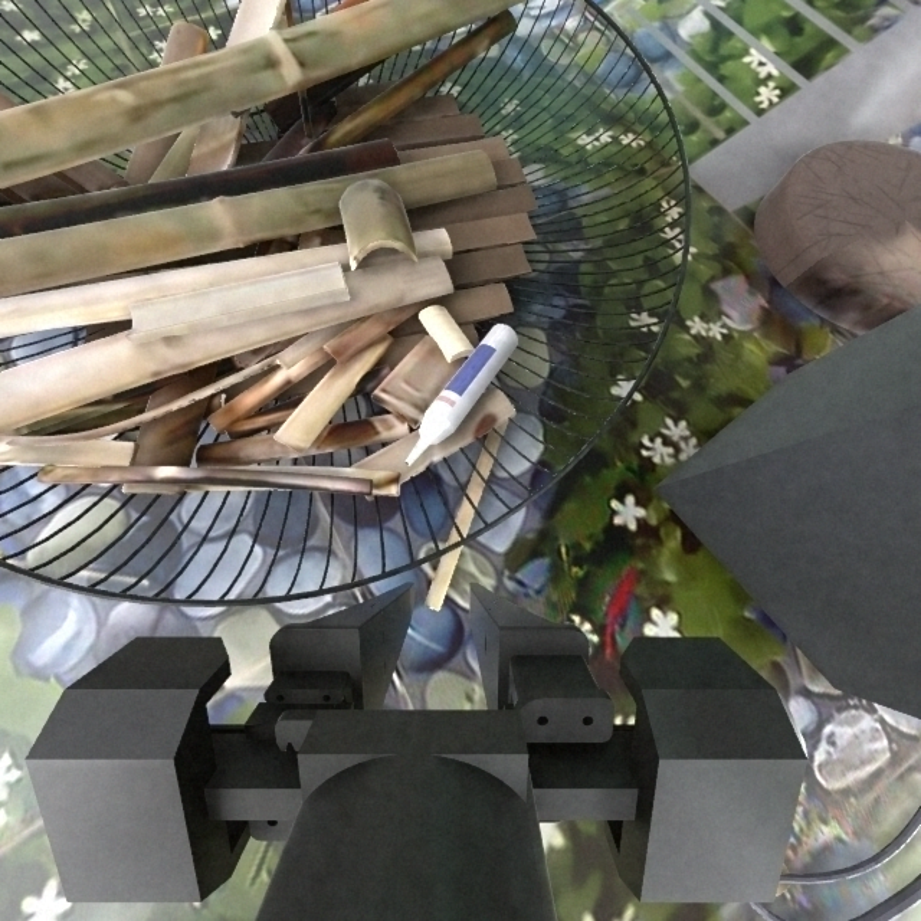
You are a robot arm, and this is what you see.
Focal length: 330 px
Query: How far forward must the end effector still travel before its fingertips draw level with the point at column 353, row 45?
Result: 0.095 meters
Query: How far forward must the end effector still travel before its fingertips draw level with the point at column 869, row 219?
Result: 0.110 meters
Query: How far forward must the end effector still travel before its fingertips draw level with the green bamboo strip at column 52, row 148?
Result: 0.046 meters
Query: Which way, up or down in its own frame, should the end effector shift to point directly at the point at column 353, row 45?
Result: up
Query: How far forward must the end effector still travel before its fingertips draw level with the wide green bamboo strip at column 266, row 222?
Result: 0.058 meters
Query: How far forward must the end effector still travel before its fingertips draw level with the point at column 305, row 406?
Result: 0.016 meters
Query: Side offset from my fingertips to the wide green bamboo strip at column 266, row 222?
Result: left 0.107 meters
